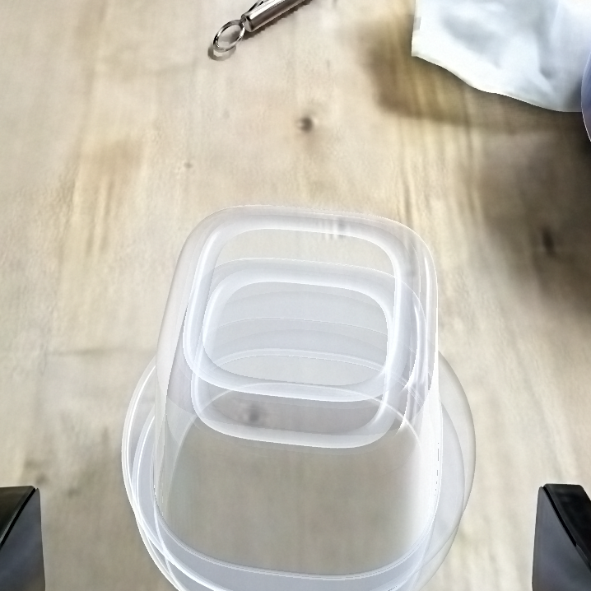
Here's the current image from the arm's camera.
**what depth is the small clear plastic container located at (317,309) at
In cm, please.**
16.3

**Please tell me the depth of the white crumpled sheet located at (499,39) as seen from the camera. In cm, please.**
30.4

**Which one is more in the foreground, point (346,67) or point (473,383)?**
point (473,383)

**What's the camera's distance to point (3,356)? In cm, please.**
25.2

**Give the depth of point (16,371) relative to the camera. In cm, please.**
25.0

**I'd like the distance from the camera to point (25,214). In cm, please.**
28.2

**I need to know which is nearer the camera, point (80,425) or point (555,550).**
point (555,550)

